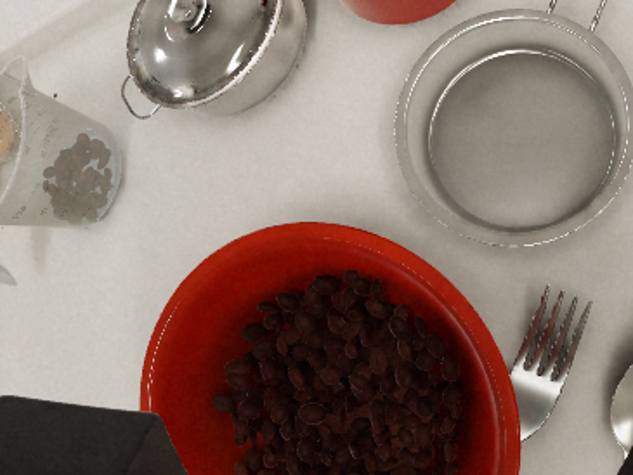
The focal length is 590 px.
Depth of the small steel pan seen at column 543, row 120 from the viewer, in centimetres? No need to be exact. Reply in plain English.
Somewhere near 24 centimetres.

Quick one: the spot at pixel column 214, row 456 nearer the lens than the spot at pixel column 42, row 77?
Yep.

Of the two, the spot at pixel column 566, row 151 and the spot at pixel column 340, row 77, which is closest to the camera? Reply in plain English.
That's the spot at pixel column 566, row 151.

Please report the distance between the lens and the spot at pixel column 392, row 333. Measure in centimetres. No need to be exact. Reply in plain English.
I'd estimate 24 centimetres.

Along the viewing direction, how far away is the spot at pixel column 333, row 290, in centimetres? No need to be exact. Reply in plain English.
The camera is 25 centimetres from the spot at pixel column 333, row 290.

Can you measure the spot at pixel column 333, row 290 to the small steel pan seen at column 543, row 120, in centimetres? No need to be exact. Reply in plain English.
That's roughly 12 centimetres.

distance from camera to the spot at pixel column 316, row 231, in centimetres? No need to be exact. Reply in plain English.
22 centimetres or so.

